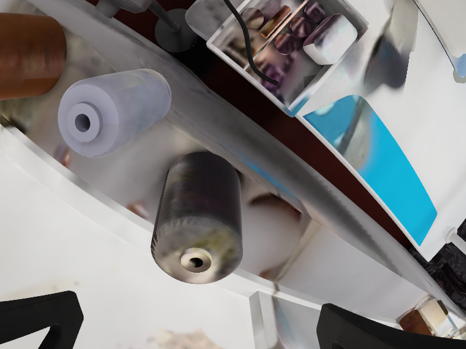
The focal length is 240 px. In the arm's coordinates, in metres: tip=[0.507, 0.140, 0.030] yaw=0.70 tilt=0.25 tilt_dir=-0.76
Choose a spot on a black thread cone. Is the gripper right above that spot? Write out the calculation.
Black thread cone: pixel (210, 240)
Where the gripper would land: (203, 211)
Gap right in the image ≈ 0.003 m
Gap up in the image ≈ -0.015 m
Image right, in the arm's axes = (cos(yaw), sin(yaw)) = (cos(0.70), sin(0.70)) = (0.765, 0.644)
Image up, in the arm's axes = (-sin(yaw), cos(yaw)) = (-0.644, 0.765)
Move = gap right * image right + gap up * image up = 0.003 * (0.765, 0.644) + (-0.015) * (-0.644, 0.765) = (0.012, -0.010) m
New position = tip + move = (0.507, 0.140) + (0.012, -0.010) = (0.519, 0.130) m
Length of the move = sqrt(0.012^2 + (-0.010)^2) = 0.016 m
Lined up (within 0.02 m)? 0.016 < 0.02, so yes
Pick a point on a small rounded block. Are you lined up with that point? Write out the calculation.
Small rounded block: pixel (329, 51)
Where the gripper would land: (203, 211)
Gap right in the image ≈ 0.107 m
Gap up in the image ≈ 0.104 m
Image right, in the arm's axes = (cos(yaw), sin(yaw)) = (cos(0.70), sin(0.70)) = (0.765, 0.644)
Image up, in the arm's axes = (-sin(yaw), cos(yaw)) = (-0.644, 0.765)
Move = gap right * image right + gap up * image up = 0.107 * (0.765, 0.644) + 0.104 * (-0.644, 0.765) = (0.015, 0.148) m
New position = tip + move = (0.507, 0.140) + (0.015, 0.148) = (0.522, 0.288) m
Length of the move = sqrt(0.015^2 + 0.148^2) = 0.149 m
Lined up (within 0.02 m)? 0.149 >= 0.02, so no
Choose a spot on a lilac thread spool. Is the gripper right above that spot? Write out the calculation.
Lilac thread spool: pixel (108, 102)
Where the gripper would land: (203, 211)
Gap right in the image ≈ -0.042 m
Gap up in the image ≈ 0.068 m
Image right, in the arm's axes = (cos(yaw), sin(yaw)) = (cos(0.70), sin(0.70)) = (0.765, 0.644)
Image up, in the arm's axes = (-sin(yaw), cos(yaw)) = (-0.644, 0.765)
Move = gap right * image right + gap up * image up = -0.042 * (0.765, 0.644) + 0.068 * (-0.644, 0.765) = (-0.076, 0.025) m
New position = tip + move = (0.507, 0.140) + (-0.076, 0.025) = (0.431, 0.165) m
Length of the move = sqrt((-0.076)^2 + 0.025^2) = 0.080 m
Lined up (within 0.02 m)? 0.080 >= 0.02, so no
